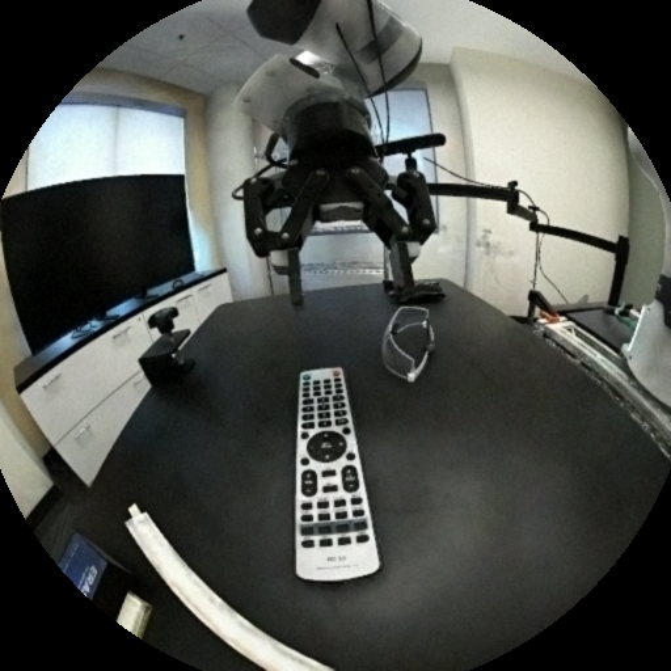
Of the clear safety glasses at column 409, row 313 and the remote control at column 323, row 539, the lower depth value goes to the remote control.
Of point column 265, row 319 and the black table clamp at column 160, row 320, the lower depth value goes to the black table clamp at column 160, row 320.
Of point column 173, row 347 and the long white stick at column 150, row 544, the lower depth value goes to the long white stick at column 150, row 544.
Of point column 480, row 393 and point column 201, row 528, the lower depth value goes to point column 201, row 528.
